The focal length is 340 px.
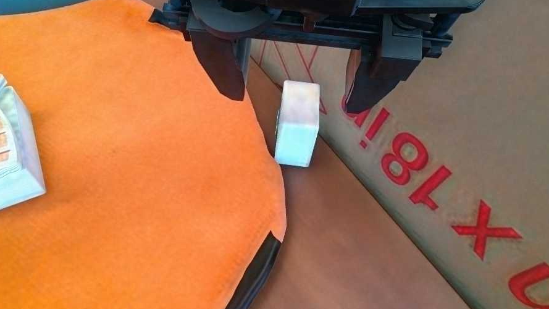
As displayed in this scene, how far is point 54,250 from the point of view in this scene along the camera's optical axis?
0.529 ft

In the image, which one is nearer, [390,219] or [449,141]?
[449,141]

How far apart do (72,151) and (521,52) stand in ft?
0.716

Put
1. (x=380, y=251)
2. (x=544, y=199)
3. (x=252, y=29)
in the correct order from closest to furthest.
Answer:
(x=252, y=29) → (x=544, y=199) → (x=380, y=251)

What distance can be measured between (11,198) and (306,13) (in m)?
0.167

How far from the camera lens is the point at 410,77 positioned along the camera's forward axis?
0.160 m

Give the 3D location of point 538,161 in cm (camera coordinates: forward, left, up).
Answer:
(12.6, -9.5, -0.3)

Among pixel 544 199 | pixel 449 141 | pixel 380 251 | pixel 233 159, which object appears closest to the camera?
pixel 544 199

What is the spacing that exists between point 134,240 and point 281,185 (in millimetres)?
78

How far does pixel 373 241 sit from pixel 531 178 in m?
0.076

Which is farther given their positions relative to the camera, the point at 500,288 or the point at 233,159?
the point at 233,159

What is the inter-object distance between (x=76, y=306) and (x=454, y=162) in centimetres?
17.6

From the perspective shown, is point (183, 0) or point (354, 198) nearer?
point (183, 0)

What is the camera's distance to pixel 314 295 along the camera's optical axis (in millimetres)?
160

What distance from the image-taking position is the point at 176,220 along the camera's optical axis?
0.175m

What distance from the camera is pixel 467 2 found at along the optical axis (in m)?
0.100

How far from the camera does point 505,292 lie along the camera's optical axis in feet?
0.500

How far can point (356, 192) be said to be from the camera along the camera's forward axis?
0.198 meters

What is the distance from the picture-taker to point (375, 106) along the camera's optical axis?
183mm

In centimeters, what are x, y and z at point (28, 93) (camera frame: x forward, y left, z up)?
(22.3, 16.1, 4.0)

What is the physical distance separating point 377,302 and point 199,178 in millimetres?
110

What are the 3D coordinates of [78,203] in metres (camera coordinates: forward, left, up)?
(0.177, 0.101, -0.025)

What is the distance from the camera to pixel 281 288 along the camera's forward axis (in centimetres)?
16.1
